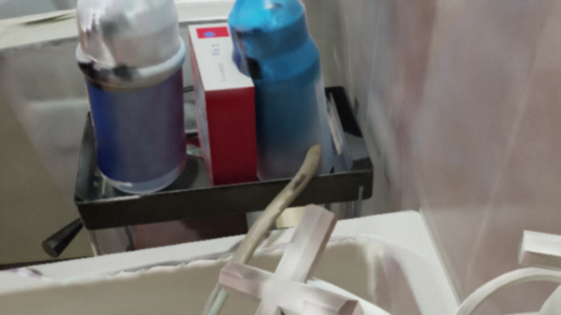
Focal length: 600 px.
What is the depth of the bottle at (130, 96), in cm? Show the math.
Real span ≈ 10.0 cm
Endpoints: (87, 97), (182, 95)
Apparent span = √((182 − 87)² + (97 − 95)²) = 95 px
Distance = focal length × real span / apparent span = 600 × 10.0 / 95 = 63.2 cm
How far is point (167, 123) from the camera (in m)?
0.66
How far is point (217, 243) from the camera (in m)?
0.57
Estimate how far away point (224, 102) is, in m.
0.61
